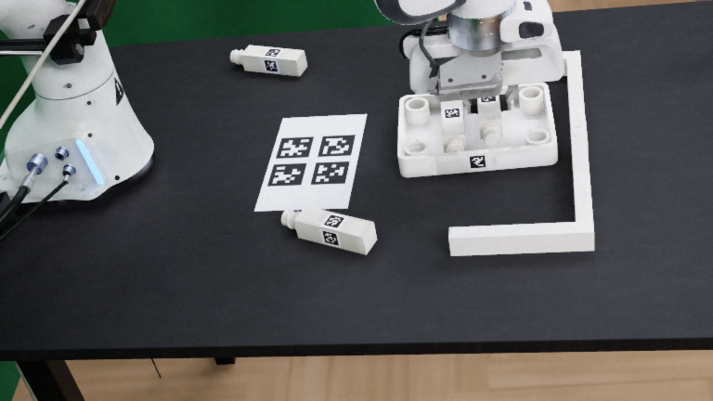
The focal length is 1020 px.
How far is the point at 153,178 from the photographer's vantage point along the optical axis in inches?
57.27

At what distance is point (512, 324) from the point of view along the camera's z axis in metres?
1.14

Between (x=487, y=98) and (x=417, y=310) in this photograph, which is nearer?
(x=417, y=310)

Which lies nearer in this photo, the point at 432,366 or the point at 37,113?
the point at 37,113

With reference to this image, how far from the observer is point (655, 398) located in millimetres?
1926

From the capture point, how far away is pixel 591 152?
53.10 inches

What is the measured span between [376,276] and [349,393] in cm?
86.9

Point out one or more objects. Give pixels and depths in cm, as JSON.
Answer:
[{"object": "white desk leg", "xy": [275, 64], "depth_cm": 160.5}]

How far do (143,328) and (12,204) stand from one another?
0.873 ft

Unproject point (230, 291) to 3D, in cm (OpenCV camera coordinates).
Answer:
(-15.4, 11.1, 125.2)

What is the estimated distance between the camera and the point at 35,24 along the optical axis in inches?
49.01

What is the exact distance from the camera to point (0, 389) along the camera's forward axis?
83.45 inches

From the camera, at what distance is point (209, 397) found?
2.10 m

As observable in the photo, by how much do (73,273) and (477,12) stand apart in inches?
24.05

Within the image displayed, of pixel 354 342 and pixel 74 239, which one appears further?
pixel 74 239

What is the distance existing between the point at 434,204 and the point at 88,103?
18.65 inches

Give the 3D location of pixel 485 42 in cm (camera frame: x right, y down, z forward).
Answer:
(15.9, -19.6, 126.7)

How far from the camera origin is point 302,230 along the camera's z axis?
129.5 centimetres
